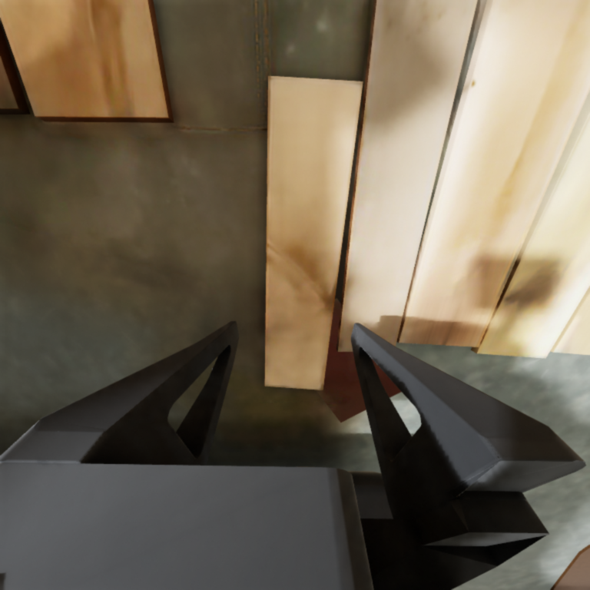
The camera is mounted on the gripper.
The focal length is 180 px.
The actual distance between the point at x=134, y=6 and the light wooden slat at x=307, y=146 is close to 11 centimeters.
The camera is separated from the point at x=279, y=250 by 13 centimeters.
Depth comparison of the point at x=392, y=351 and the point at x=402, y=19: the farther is the point at x=402, y=19.
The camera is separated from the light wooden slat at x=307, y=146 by 11 centimeters.
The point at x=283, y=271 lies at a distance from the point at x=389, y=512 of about 18 centimeters.
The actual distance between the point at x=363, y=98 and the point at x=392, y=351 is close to 14 centimeters.
